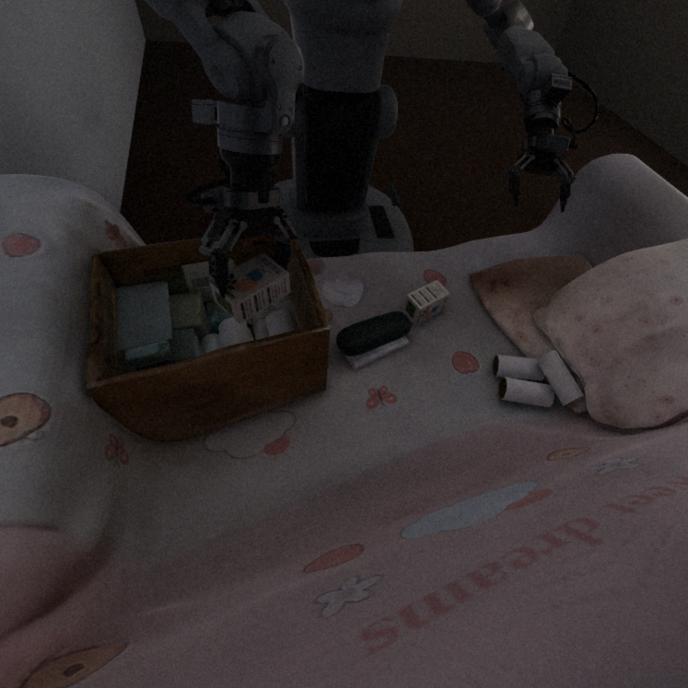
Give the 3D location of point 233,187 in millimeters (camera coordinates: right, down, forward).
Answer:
(-129, -201, 546)

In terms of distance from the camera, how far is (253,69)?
449 millimetres

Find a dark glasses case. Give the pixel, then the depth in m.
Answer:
(378, 336), 0.827 m

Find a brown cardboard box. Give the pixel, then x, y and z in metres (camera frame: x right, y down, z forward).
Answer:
(285,357), at (-0.074, 0.016, 0.685)

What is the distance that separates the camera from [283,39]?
0.435m

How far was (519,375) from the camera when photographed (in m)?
0.805

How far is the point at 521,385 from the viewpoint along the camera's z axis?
2.531 feet

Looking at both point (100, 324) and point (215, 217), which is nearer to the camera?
point (215, 217)

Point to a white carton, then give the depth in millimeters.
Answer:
(256,295), 612 millimeters

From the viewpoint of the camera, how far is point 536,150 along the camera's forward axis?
725 millimetres

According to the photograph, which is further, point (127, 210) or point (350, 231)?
point (127, 210)

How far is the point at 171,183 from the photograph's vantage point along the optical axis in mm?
1886

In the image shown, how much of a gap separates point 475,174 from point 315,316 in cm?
178.2

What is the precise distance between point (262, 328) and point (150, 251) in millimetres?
221

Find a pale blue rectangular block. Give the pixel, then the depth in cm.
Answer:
(145,303), 76.2 cm

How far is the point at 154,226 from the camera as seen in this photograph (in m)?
1.721

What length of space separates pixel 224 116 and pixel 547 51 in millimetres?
732

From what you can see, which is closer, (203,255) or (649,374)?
(649,374)

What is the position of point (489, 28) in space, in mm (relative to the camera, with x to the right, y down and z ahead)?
(381, -827, 928)

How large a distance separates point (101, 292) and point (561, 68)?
35.48 inches

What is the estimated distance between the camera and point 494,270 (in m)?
0.980
